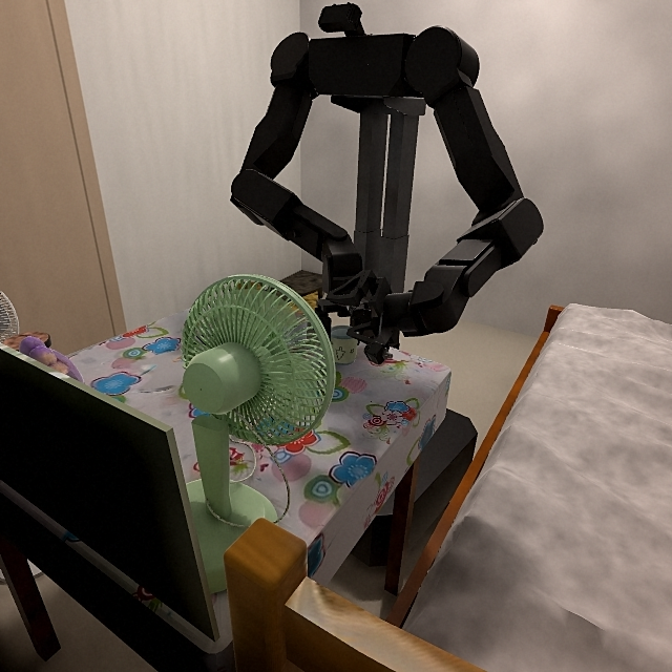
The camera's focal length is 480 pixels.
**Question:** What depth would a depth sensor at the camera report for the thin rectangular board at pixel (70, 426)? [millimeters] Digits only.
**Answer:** 478

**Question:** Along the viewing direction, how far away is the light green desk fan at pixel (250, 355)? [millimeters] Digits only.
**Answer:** 568

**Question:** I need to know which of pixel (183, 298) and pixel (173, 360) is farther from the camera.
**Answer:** pixel (183, 298)

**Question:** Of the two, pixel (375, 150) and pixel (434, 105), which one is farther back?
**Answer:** pixel (375, 150)

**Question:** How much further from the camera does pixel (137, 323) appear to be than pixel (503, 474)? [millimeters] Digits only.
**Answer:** 1289

